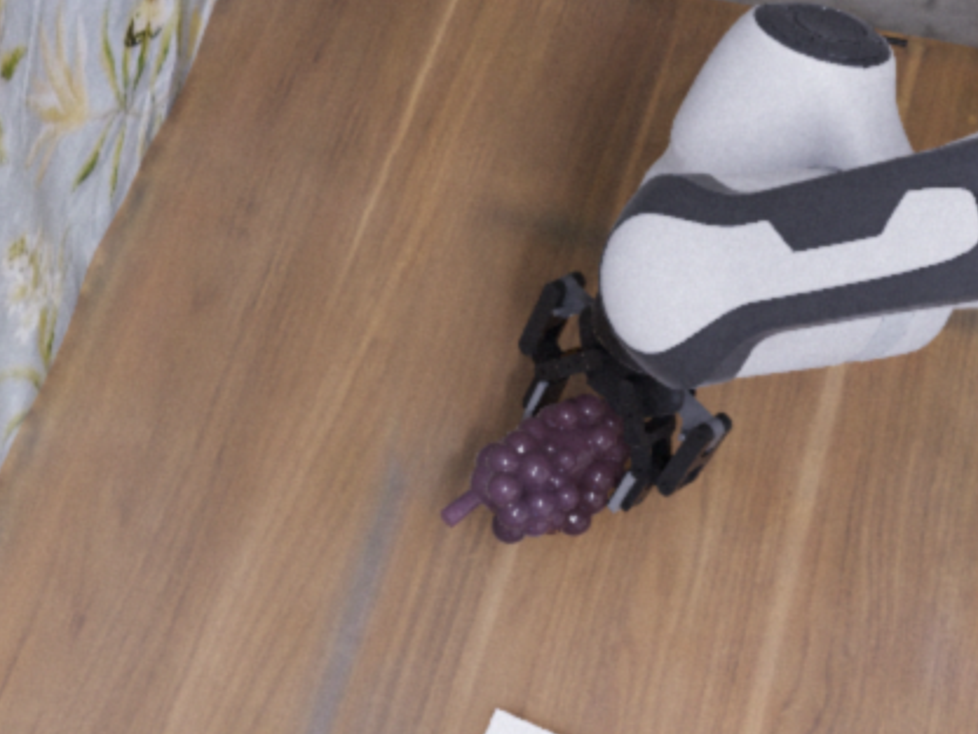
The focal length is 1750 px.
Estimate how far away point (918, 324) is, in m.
0.830
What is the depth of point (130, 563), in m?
1.157
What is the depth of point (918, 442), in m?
1.142
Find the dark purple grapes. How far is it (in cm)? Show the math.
Position in the image: (566, 460)
Endpoints: (502, 542), (594, 394)
Apparent size = √((594 - 502)² + (542 - 394)²) = 174 px
True size ≈ 10.8 cm
Depth = focal length × true size / apparent size = 1750 × 10.8 / 174 = 108.6 cm
